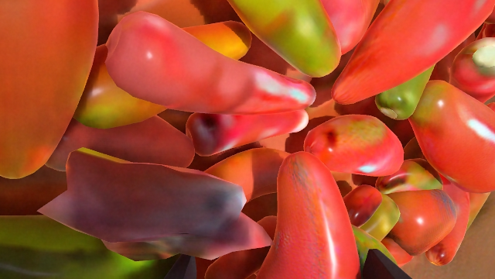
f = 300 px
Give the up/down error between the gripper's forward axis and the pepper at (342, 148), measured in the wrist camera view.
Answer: up 1.5 cm
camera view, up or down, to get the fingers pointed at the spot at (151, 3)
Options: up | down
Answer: up
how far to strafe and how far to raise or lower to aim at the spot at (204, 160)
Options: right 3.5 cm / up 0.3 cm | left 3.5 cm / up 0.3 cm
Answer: left 3.5 cm / up 0.3 cm
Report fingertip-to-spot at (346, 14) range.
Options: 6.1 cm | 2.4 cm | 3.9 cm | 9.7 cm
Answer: 9.7 cm
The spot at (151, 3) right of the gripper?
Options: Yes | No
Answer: No
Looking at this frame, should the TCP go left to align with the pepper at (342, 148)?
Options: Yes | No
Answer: No
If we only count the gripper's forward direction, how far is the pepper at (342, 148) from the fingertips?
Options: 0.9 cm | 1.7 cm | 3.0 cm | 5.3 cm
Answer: 5.3 cm
